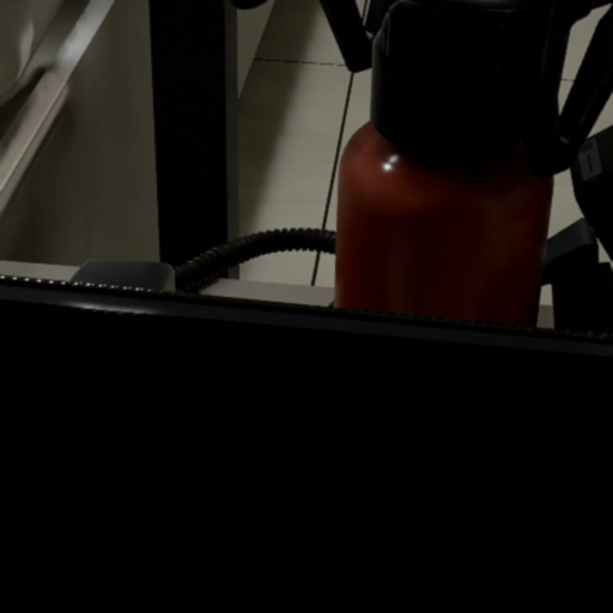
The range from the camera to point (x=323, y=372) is 11.2 in.
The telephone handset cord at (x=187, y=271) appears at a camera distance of 28.2 in.
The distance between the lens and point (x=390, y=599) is 12.4 in.
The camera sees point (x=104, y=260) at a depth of 25.8 in.
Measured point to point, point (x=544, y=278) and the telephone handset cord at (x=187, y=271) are 7.8 in apart.
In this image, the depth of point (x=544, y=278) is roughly 23.1 in.
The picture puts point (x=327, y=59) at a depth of 72.7 in.
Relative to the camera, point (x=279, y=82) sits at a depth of 70.4 in.
